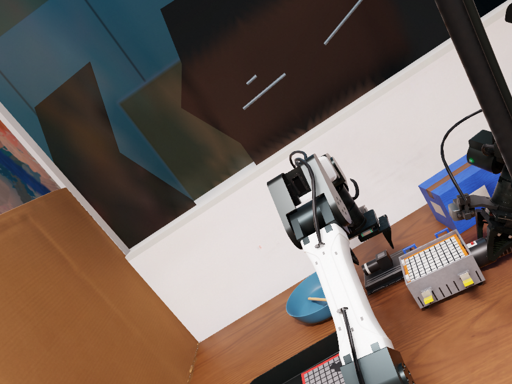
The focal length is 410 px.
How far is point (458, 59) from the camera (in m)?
1.10
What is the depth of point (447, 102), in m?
1.14
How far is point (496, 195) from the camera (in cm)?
76.0
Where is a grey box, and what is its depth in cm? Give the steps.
Location: (461, 270)
Opposite edges: (406, 284), (471, 252)
Size in pixels = √((471 - 406)² + (284 - 252)²) = 72 px
Actual size ≈ 13.6 cm
Depth = focal length · actual size / size in pixels = 410 · 13.6 / 72 = 77.4 cm
